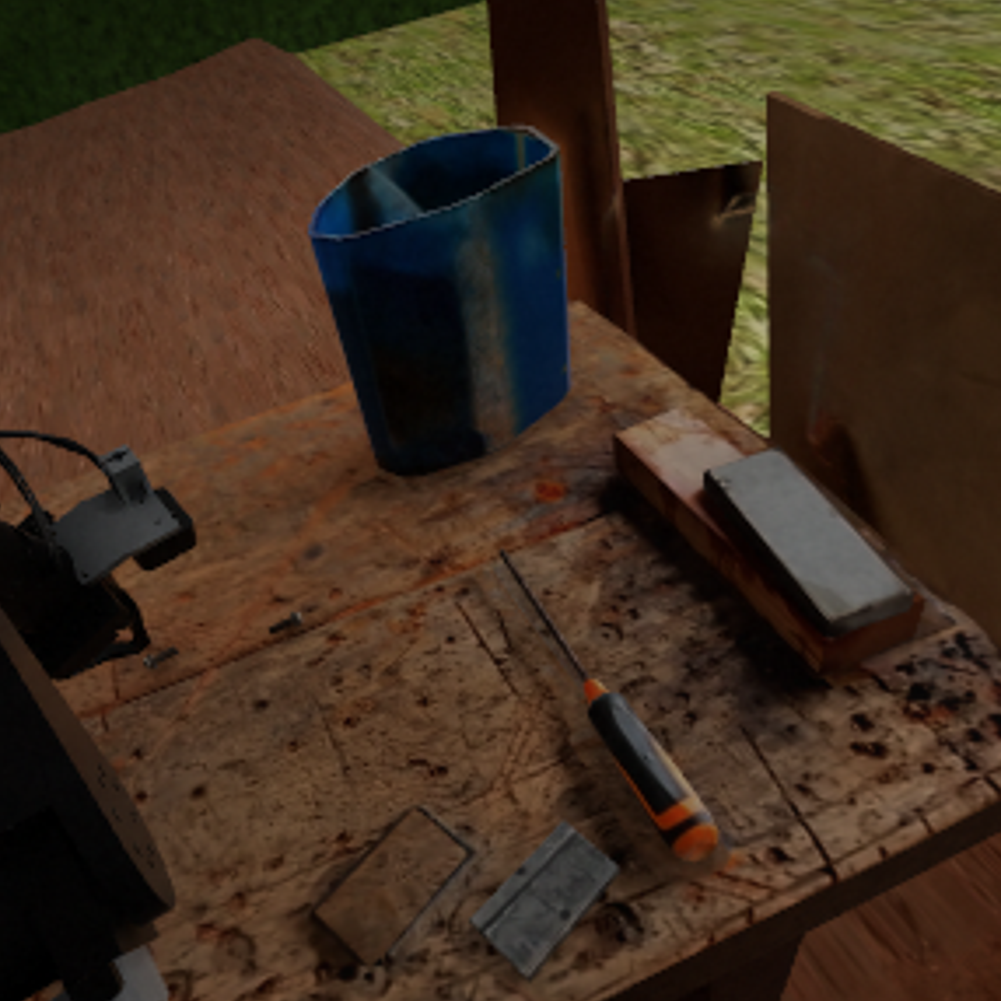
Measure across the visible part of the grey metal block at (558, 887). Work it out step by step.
Actual size ≈ 8.4 cm
Edge pixels: (498, 951), (598, 847)
Size in pixels = √((598 − 498)² + (951 − 847)²) = 144 px
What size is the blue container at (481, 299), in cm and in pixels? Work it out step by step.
Actual size ≈ 27.1 cm
Edge pixels: (419, 143), (507, 444)
Size in pixels = √((507 − 419)² + (444 − 143)²) = 314 px
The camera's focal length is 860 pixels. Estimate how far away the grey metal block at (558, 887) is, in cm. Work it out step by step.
Depth = focal length × actual size ÷ size in pixels = 860 × 8.4 ÷ 144 = 50.2 cm
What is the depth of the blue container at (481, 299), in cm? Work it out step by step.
Depth = focal length × actual size ÷ size in pixels = 860 × 27.1 ÷ 314 = 74.2 cm
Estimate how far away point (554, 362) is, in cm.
79.6
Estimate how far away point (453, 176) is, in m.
0.77
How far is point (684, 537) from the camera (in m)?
0.68
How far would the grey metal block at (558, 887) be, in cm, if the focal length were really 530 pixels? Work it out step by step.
Depth = focal length × actual size ÷ size in pixels = 530 × 8.4 ÷ 144 = 30.9 cm
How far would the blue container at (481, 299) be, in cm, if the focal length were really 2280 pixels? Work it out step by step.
Depth = focal length × actual size ÷ size in pixels = 2280 × 27.1 ÷ 314 = 196.8 cm
